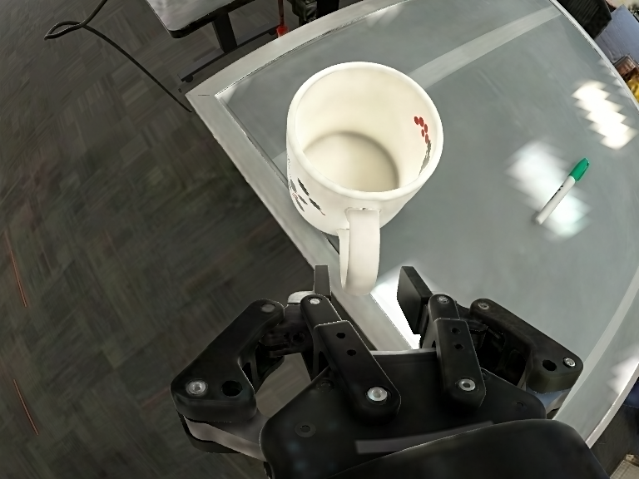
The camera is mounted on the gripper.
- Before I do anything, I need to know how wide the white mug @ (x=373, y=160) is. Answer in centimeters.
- 7.4 cm
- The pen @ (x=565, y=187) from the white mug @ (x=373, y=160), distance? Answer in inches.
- 8.9 in
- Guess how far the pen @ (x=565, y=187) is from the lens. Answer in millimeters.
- 258 mm
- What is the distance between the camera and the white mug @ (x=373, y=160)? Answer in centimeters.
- 25.7 cm
